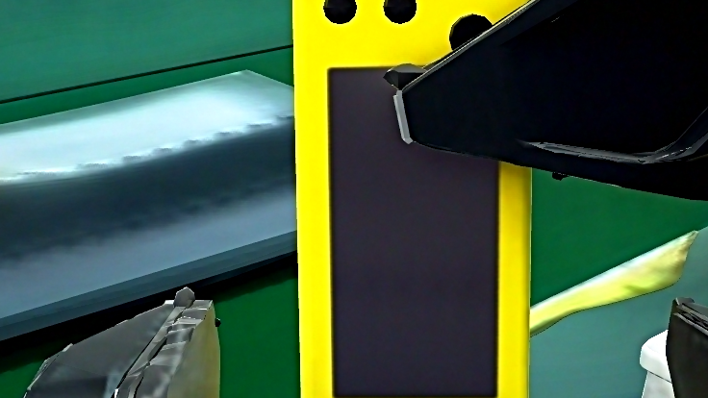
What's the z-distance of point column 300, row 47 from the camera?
11.0 centimetres
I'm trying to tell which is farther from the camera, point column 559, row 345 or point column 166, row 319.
point column 559, row 345
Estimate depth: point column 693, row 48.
10.1 centimetres
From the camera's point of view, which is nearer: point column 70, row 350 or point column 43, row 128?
point column 70, row 350
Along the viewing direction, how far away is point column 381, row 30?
10.9 centimetres
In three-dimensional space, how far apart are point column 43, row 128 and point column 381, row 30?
52.5 centimetres
